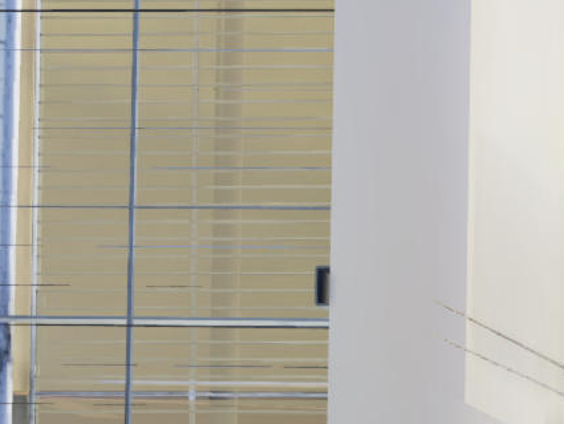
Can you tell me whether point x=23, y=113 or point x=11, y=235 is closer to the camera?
point x=11, y=235
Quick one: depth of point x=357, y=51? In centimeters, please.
298 cm
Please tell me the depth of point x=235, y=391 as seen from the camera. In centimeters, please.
440 cm
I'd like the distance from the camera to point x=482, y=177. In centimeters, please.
362 cm
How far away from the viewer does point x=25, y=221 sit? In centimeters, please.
434 cm
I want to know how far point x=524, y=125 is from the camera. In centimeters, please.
390 cm
